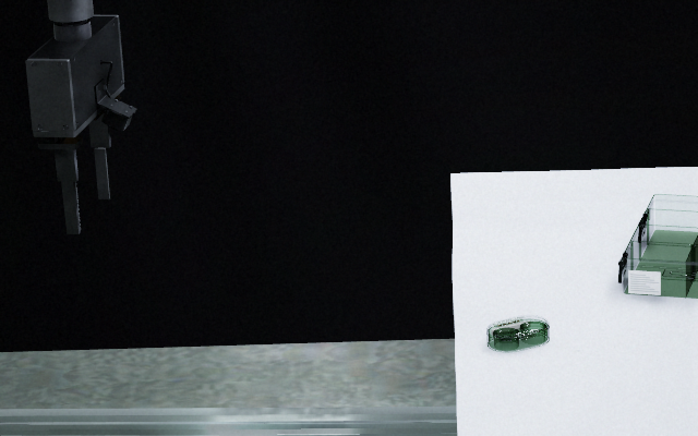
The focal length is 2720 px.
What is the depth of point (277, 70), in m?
3.824
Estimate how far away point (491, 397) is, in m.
2.470
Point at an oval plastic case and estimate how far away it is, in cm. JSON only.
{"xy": [520, 335], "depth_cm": 256.0}
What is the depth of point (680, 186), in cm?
298.5
